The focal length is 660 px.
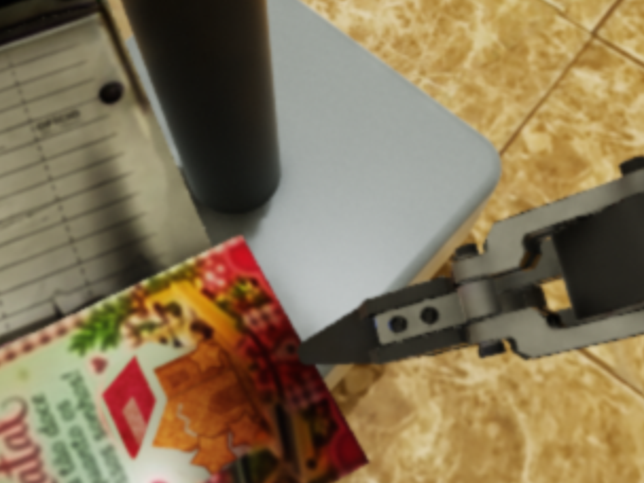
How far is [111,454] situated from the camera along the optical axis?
22.7 cm

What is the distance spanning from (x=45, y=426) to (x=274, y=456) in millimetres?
83

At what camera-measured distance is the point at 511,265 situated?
169mm

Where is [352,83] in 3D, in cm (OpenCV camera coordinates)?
(4.5, -22.8, 98.6)

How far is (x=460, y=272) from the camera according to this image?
0.174m

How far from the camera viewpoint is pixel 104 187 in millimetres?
272

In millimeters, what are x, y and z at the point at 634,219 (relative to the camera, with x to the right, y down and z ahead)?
(71, -5, 150)

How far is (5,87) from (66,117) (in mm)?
32

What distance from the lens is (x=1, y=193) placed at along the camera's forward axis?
27.0cm

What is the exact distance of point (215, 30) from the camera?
57.3 cm

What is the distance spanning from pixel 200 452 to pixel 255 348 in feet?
0.138

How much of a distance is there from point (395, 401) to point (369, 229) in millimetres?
331

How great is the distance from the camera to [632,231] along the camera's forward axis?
15.1cm

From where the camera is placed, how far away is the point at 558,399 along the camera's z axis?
3.509 feet

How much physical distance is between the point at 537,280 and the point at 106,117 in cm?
18.8

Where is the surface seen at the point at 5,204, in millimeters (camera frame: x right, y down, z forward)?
(-129, -14, 268)

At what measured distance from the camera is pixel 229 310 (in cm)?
24.8
